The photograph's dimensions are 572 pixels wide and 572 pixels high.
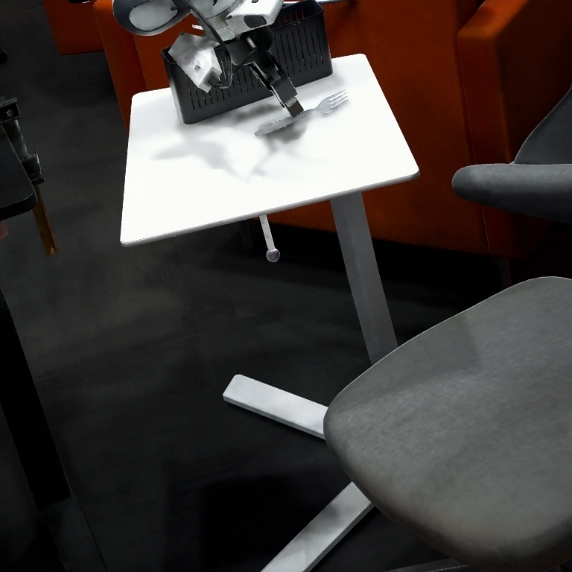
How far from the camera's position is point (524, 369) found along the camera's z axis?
2.399m

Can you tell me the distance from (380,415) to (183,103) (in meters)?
0.591

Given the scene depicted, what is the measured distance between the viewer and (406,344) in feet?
8.294

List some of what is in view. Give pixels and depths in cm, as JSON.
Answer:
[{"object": "white fork", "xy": [267, 129], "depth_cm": 256.9}]

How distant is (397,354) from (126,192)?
0.466 metres

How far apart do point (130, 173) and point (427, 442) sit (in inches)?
24.26

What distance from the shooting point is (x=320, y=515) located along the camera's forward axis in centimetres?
282.6

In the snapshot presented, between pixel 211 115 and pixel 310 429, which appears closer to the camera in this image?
pixel 211 115

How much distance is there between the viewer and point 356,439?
7.786 ft

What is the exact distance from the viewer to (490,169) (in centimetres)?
266.3

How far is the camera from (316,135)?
8.326ft

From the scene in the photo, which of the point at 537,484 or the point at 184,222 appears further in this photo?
the point at 184,222

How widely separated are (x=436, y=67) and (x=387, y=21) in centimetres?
11.5

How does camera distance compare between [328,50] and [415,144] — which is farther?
[415,144]

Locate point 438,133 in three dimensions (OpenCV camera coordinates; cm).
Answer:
(26.8, -26.8, 299.1)

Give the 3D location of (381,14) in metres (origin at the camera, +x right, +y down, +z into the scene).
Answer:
(0.164, -0.464, 2.905)

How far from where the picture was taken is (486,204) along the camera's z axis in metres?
2.731

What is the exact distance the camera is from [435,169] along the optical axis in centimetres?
304.0
